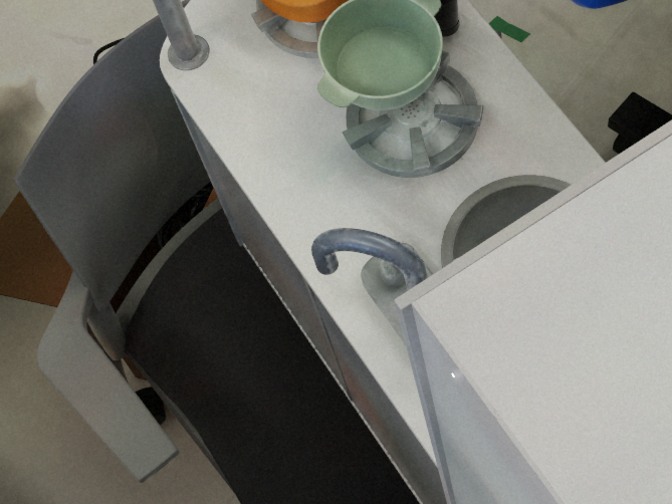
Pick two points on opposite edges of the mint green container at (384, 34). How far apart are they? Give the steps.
True size: about 12.0 cm
Opposite edges: (317, 48), (442, 48)
Size in the image = 442 - 317 = 125 px
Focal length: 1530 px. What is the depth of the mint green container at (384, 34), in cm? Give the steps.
Distance = focal length * true size / size in the image = 1530 * 12.0 / 125 = 146.9 cm
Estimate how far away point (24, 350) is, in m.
2.382
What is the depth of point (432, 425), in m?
1.211
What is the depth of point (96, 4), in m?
2.705
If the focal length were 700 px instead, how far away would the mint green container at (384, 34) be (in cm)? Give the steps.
Distance = focal length * true size / size in the image = 700 * 12.0 / 125 = 67.2 cm
